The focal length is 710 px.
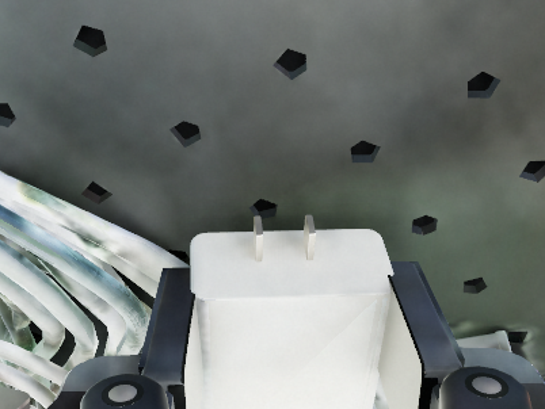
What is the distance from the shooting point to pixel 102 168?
0.144 m

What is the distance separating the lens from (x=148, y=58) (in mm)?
128

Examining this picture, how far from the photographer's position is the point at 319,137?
14.0cm

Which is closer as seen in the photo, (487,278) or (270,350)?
(270,350)

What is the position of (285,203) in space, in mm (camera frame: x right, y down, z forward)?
(3, 0, 152)

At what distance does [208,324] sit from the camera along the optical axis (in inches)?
5.08

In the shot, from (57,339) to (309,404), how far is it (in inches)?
2.47

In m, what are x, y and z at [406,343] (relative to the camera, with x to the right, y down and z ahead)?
(0.022, 0.023, 0.117)

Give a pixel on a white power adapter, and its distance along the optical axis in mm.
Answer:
(312, 350), 136 mm

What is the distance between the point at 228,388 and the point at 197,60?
0.212 ft

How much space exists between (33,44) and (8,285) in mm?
50

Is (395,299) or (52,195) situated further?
(52,195)

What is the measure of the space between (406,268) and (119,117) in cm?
6.2

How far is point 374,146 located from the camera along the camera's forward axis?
0.476 ft

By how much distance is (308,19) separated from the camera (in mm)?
123

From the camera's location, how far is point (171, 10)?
0.121 m

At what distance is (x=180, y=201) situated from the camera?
5.93 inches
